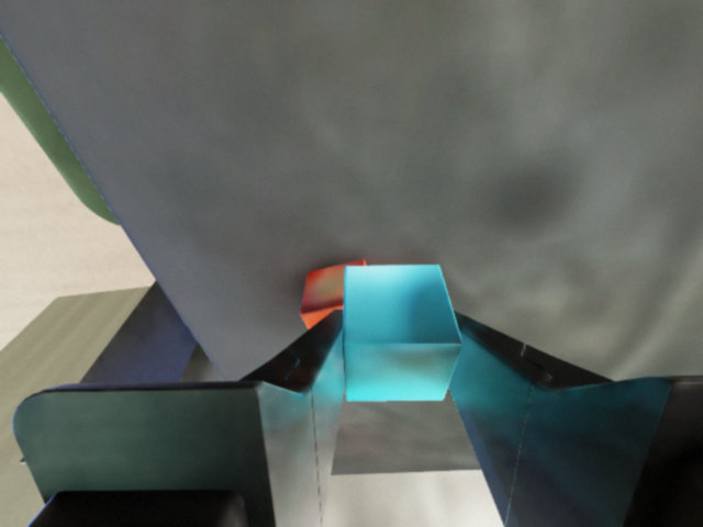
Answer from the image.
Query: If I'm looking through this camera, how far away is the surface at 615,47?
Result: ~10.6 centimetres
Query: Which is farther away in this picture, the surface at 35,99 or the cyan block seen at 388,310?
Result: the surface at 35,99
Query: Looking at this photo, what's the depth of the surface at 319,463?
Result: ~6.6 centimetres
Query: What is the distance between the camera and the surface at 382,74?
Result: ~11.1 centimetres
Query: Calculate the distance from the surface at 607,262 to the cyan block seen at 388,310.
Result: ~13.7 centimetres
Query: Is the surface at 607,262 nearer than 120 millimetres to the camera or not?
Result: no
